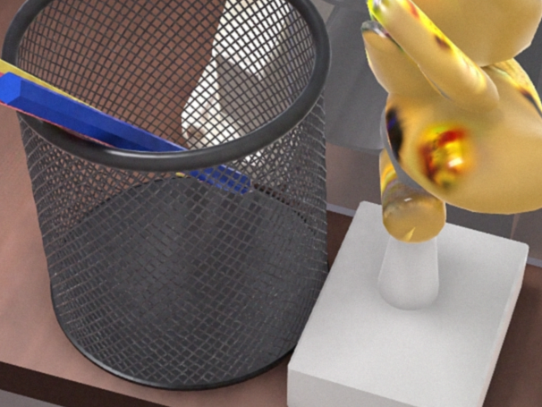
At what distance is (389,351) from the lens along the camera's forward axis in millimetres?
433

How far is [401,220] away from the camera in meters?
0.409

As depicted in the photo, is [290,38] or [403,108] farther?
[290,38]

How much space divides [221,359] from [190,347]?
10 mm

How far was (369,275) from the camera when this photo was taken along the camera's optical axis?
452 mm

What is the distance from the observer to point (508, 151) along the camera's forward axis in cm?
33.6

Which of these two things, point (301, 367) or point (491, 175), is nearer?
point (491, 175)

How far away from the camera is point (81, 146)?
1.261 ft

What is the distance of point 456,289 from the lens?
1.473ft

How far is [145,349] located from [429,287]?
0.088m

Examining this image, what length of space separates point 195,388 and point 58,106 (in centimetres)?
12.1

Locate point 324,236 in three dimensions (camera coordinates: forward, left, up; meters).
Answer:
(0.454, -0.016, -0.010)

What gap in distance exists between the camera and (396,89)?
1.193 feet

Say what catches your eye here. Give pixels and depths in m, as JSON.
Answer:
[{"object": "black mesh cup", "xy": [175, 323], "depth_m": 0.427}, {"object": "blue coloured pencil", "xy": [76, 120], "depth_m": 0.368}]

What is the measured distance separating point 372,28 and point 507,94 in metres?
0.042

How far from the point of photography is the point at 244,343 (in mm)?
440

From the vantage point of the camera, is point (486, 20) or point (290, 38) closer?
point (486, 20)

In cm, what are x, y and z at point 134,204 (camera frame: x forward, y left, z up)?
(49.7, 4.5, 0.0)
